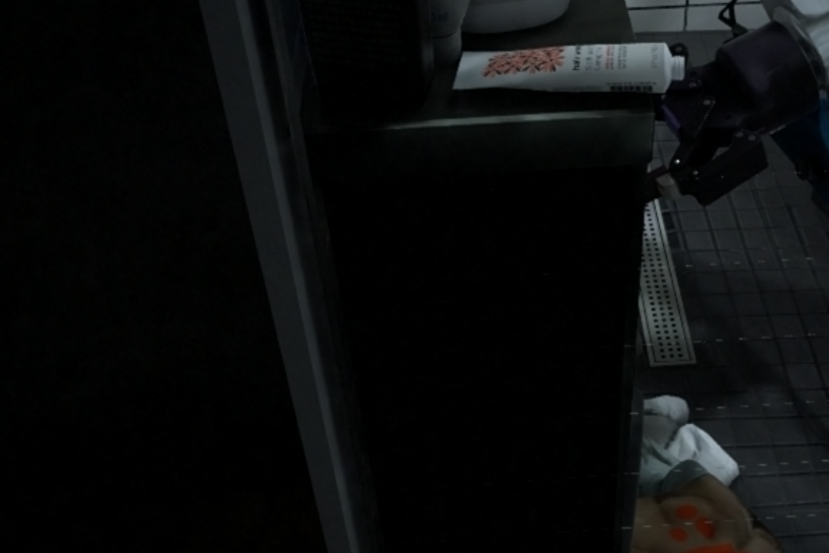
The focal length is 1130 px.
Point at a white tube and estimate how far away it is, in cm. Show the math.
Position in the image: (616, 68)
Edges: (458, 68), (684, 68)
Span in pixels = 684 − 458 = 226 px
Physical span ≈ 13.6 cm
Distance = focal length × physical span / span in pixels = 1130 × 13.6 / 226 = 68.0 cm
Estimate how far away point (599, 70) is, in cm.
66.2
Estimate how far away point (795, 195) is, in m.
2.043
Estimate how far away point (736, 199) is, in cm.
203.3
